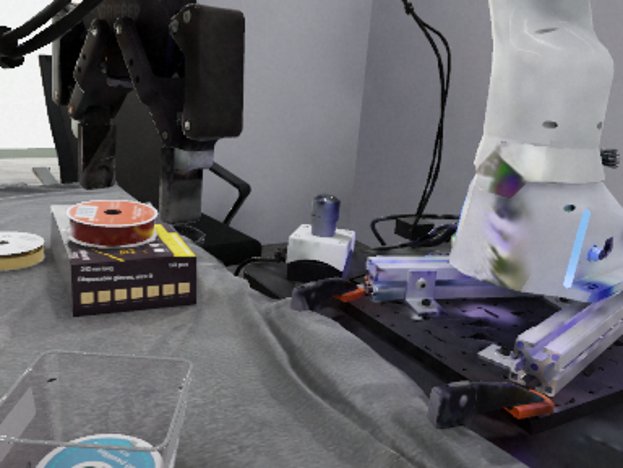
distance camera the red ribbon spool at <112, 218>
Approx. 27.3 in

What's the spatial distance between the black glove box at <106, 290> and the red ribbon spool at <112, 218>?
Approx. 3.4 in

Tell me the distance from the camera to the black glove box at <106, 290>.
Approx. 25.7 in

